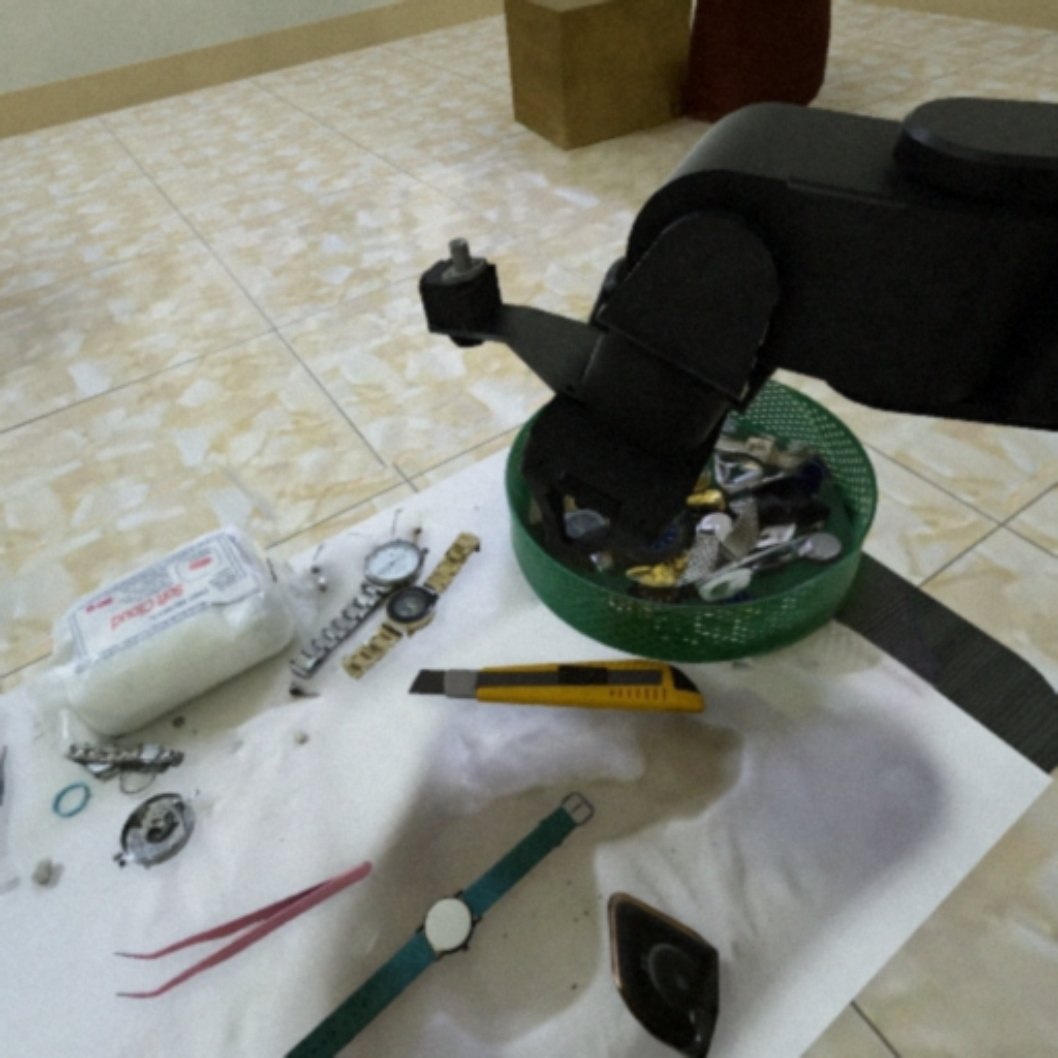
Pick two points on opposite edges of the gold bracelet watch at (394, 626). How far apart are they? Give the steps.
True size ~ 12.0 cm
Edges: (348, 673), (479, 542)
Size in pixels = sqrt((479 - 348)**2 + (673 - 542)**2) = 185 px
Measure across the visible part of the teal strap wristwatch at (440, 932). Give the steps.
True size ~ 2.1 cm
Edges: (424, 917), (458, 950)
Size in pixels = sqrt((458 - 424)**2 + (950 - 917)**2) = 47 px
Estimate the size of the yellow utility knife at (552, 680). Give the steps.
True size ~ 16.1 cm
Edges: (417, 674), (698, 688)
Size in pixels = sqrt((698 - 417)**2 + (688 - 674)**2) = 281 px
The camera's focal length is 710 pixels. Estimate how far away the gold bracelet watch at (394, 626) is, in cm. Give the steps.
Depth = focal length * true size / size in pixels = 710 * 12.0 / 185 = 46.1 cm
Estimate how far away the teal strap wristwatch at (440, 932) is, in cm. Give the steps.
Depth = focal length * true size / size in pixels = 710 * 2.1 / 47 = 31.7 cm
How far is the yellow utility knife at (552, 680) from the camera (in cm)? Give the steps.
Depth = focal length * true size / size in pixels = 710 * 16.1 / 281 = 40.7 cm
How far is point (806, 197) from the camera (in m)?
0.187
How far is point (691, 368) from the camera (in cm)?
23.1
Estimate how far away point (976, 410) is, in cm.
21.9
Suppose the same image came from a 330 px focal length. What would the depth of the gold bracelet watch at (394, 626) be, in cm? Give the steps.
Depth = focal length * true size / size in pixels = 330 * 12.0 / 185 = 21.4 cm
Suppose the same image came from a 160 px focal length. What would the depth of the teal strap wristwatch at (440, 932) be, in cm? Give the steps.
Depth = focal length * true size / size in pixels = 160 * 2.1 / 47 = 7.1 cm
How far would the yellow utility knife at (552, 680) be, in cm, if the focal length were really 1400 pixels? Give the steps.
Depth = focal length * true size / size in pixels = 1400 * 16.1 / 281 = 80.2 cm
